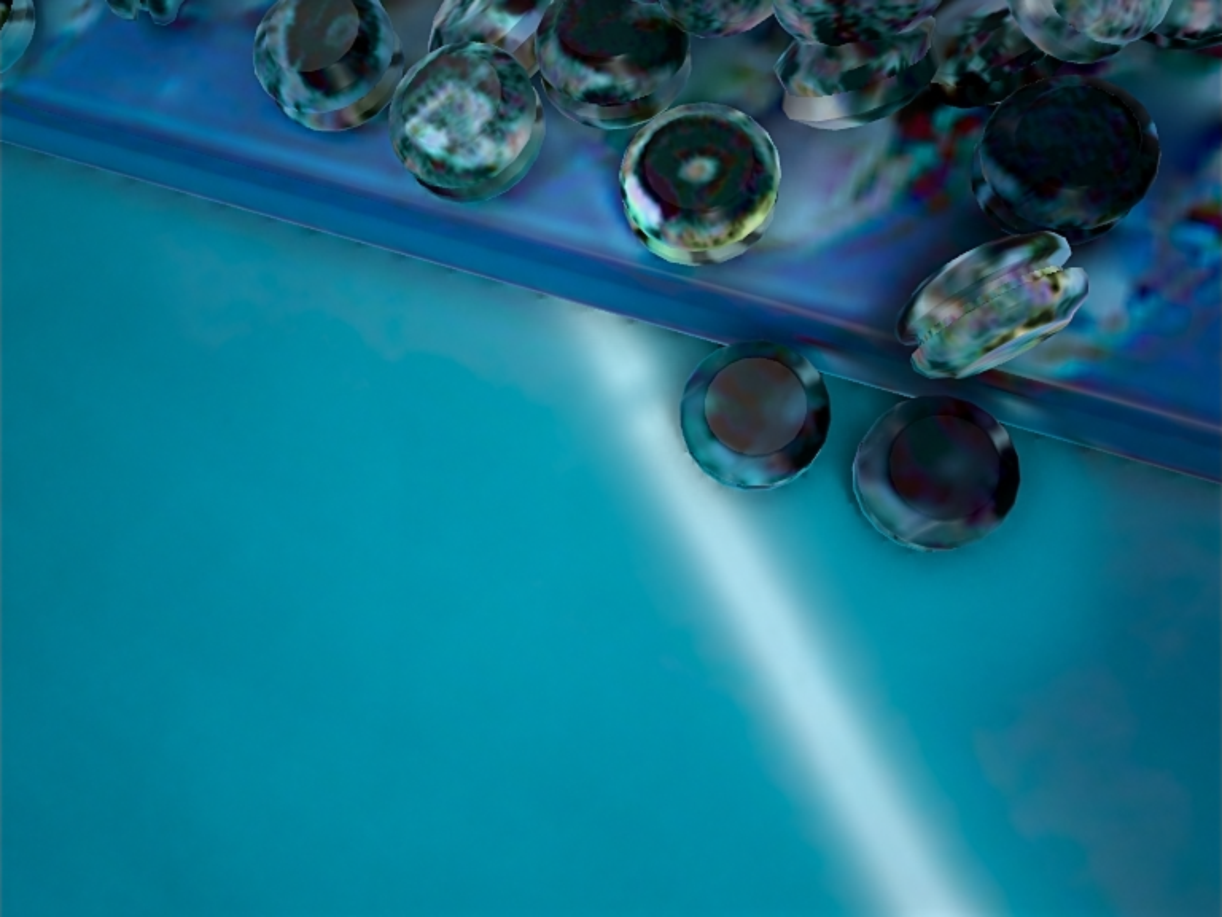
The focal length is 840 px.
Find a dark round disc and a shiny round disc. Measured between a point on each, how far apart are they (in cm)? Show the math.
Dark round disc: at (1055, 183), depth ≈ 10.9 cm
Shiny round disc: at (764, 438), depth ≈ 12.2 cm
Gap across the image ≈ 4.8 cm
Depth gap = 12.2 − 10.9 = 1.3 cm
Total distance = √(gap across the image² + depth gap²) = √(4.8² + 1.3²) = 5.0 cm
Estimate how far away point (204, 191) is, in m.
0.151
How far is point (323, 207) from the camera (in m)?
0.139
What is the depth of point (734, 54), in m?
0.133
